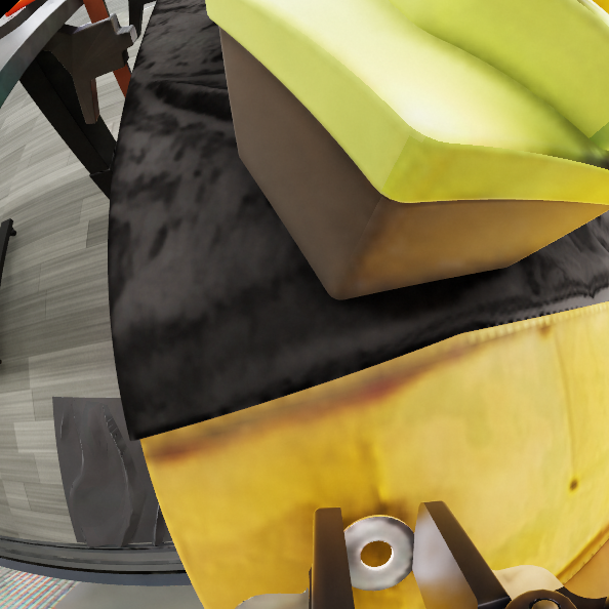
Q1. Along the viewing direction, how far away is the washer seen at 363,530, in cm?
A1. 6.2 centimetres

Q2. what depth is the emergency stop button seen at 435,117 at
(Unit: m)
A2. 0.022 metres

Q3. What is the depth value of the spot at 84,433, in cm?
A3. 80.7 centimetres

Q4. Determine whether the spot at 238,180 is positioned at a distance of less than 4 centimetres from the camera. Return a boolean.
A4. false

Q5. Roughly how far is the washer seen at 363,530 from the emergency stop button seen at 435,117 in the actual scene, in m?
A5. 0.083 metres

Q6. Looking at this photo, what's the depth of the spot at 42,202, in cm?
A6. 104.2 centimetres

